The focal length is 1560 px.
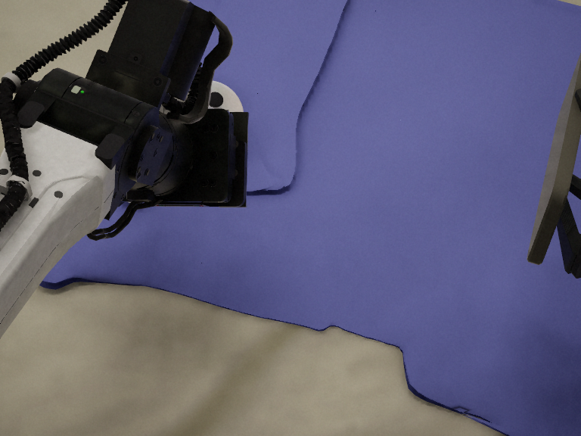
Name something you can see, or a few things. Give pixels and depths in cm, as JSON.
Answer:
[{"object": "dark grey slab", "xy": [549, 219], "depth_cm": 103.1}]

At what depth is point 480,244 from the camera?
126.2cm

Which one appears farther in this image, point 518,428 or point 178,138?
point 518,428

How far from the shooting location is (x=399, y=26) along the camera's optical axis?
136.6 cm

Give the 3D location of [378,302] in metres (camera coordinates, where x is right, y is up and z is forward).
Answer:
(0.069, -0.066, 1.229)

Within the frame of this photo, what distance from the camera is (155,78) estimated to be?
0.97 m

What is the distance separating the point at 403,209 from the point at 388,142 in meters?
0.07

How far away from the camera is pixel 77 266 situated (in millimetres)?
1217

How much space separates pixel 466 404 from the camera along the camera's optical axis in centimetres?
118.6

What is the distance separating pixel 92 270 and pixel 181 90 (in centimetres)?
26.4

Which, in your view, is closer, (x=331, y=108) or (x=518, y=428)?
(x=518, y=428)

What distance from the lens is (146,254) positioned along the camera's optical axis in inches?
48.35

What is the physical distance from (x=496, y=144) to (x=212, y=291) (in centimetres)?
27.4

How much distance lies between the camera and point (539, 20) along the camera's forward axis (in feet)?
4.52

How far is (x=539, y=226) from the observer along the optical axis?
41.11 inches

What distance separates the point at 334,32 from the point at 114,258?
0.947 ft

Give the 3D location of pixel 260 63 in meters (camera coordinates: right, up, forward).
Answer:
(-0.025, 0.131, 1.324)

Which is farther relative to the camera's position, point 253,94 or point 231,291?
point 253,94
